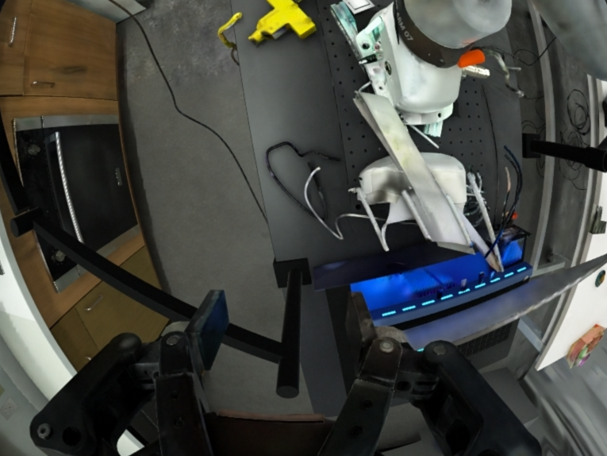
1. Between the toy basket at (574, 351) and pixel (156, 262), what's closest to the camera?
The toy basket at (574, 351).
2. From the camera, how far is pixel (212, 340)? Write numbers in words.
Ten centimetres.
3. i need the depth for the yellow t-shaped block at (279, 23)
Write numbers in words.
Thirty-five centimetres.
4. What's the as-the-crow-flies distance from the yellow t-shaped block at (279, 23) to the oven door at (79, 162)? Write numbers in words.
Ninety centimetres.
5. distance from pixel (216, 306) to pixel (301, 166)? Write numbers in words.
Thirty-nine centimetres.
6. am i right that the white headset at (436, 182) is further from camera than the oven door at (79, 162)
No.
